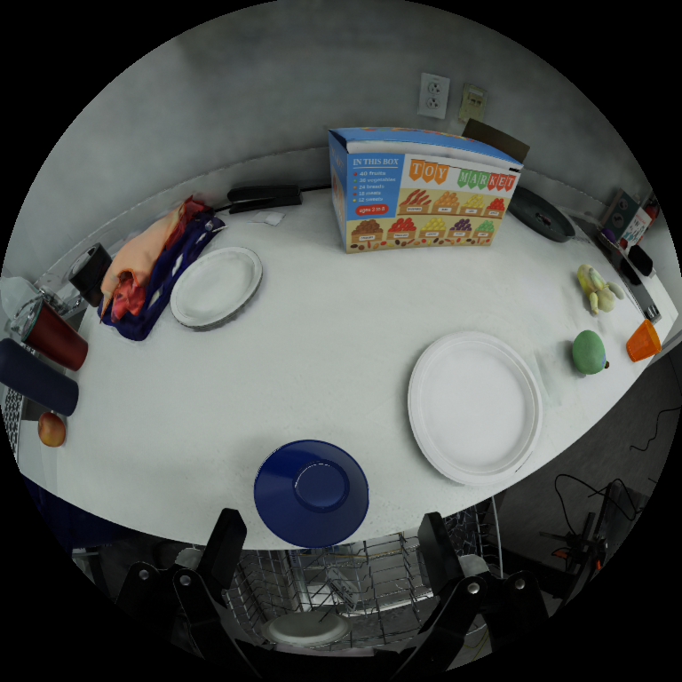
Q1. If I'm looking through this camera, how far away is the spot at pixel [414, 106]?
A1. Around 32.1 centimeters.

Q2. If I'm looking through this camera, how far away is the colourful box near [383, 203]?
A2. Around 27.8 centimeters.

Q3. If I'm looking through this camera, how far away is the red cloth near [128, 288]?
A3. Around 28.5 centimeters.

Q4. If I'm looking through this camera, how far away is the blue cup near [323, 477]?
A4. Around 19.6 centimeters.

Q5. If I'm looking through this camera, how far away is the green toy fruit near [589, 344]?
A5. Around 20.4 centimeters.

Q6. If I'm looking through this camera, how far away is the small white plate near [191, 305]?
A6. Around 30.5 centimeters.

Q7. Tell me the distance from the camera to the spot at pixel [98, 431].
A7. Roughly 21.2 centimeters.

